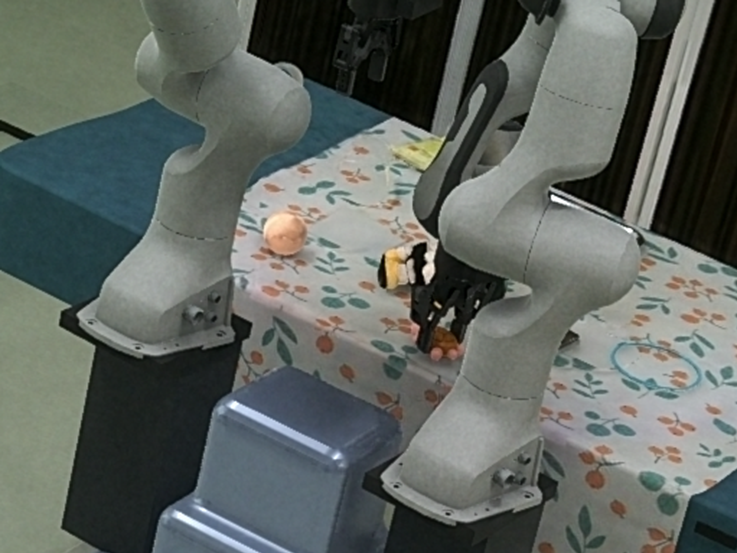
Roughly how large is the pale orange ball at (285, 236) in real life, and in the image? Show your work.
Physical size ≈ 6.4 cm
Opposite edges: (285, 210), (285, 255)
Size in the image = 255 − 210 = 45 px
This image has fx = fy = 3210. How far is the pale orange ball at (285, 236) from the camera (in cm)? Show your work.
Depth = focal length × physical size ÷ size in the image = 3210 × 6.4 ÷ 45 = 456.5 cm
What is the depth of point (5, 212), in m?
4.681
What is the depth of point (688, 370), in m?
4.564
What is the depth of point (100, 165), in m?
4.720
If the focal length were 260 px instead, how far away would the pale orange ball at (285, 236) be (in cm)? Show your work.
Depth = focal length × physical size ÷ size in the image = 260 × 6.4 ÷ 45 = 37.0 cm
